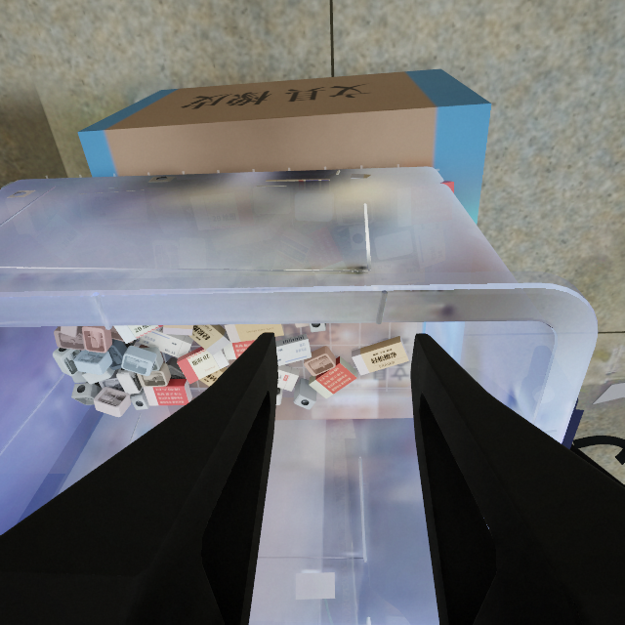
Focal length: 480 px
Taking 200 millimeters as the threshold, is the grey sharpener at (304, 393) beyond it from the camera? yes
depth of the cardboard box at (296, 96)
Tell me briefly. Somewhere near 448 millimeters.
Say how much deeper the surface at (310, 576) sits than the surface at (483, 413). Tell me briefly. Close to 280 millimeters.
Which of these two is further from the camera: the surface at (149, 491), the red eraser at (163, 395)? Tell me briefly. The red eraser at (163, 395), by depth.
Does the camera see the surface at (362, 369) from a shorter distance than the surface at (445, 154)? no
